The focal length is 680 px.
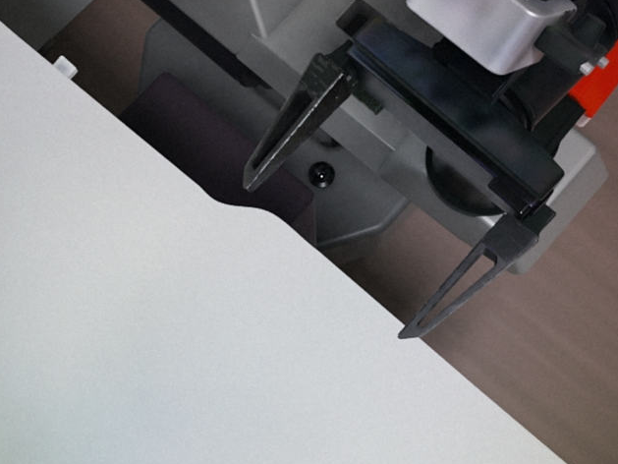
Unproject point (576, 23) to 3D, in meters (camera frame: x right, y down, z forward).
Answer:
(0.109, -0.085, 0.277)

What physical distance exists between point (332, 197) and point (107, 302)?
1.845 ft

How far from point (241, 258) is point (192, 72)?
2.125ft

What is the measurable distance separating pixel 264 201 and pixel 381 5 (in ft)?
0.836

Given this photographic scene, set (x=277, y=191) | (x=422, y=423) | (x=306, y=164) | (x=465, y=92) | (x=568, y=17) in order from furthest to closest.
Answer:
(x=306, y=164) > (x=277, y=191) > (x=422, y=423) > (x=465, y=92) > (x=568, y=17)

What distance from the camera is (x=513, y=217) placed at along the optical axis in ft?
0.920

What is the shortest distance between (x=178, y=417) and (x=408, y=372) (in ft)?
0.581

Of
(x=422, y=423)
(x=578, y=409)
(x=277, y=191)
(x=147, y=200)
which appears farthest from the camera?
(x=578, y=409)

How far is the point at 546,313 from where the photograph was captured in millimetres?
1275

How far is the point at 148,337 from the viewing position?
52.6 cm

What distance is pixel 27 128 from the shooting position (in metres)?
0.571

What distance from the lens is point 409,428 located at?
1.657ft

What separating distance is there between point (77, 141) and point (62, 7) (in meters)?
0.966

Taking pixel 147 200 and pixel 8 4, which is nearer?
pixel 147 200

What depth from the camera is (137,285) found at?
21.11 inches

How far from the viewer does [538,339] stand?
1.263m

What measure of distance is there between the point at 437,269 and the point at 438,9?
1.112 metres

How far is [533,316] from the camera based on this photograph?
4.181 feet

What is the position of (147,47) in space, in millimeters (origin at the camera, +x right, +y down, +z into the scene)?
(-266, -304, 1121)

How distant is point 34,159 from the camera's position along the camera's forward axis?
1.851ft

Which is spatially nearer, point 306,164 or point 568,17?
point 568,17

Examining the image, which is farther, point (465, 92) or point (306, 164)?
point (306, 164)

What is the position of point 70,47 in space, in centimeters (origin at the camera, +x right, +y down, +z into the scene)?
(-50.5, -38.9, 143.4)
